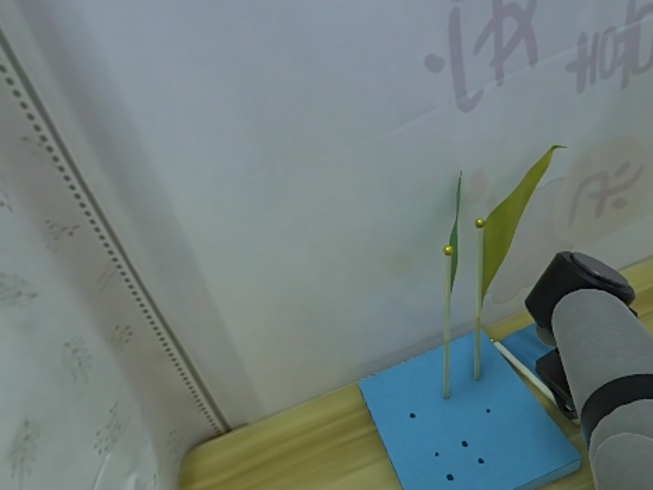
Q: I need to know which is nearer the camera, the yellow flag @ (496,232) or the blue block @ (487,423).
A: The yellow flag.
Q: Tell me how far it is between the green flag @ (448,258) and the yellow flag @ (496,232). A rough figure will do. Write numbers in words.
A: Nine centimetres.
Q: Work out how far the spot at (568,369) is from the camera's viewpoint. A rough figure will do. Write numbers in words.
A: Twenty-nine centimetres.
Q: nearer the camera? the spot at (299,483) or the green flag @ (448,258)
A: The green flag @ (448,258).
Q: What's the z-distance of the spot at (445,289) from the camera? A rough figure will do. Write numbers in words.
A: Forty-six centimetres.
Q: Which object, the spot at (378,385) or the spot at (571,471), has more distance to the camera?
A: The spot at (378,385).
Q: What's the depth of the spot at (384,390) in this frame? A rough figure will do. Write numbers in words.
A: Sixty-three centimetres.
